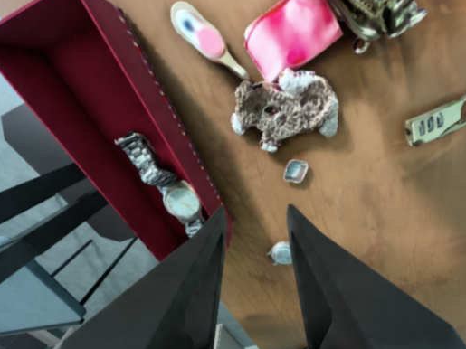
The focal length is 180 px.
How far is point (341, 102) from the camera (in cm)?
13.6
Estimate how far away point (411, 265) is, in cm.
20.6
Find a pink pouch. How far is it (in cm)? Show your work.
Location: (303, 23)
Endpoints: (273, 7), (311, 59)
Size in the image = √((311 - 273)² + (59 - 7)²) = 64 px
Actual size ≈ 3.8 cm
Distance = focal length × actual size / size in the image = 180 × 3.8 / 64 = 10.7 cm
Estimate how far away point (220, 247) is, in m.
0.10
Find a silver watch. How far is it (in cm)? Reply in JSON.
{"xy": [184, 199], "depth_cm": 15.8}
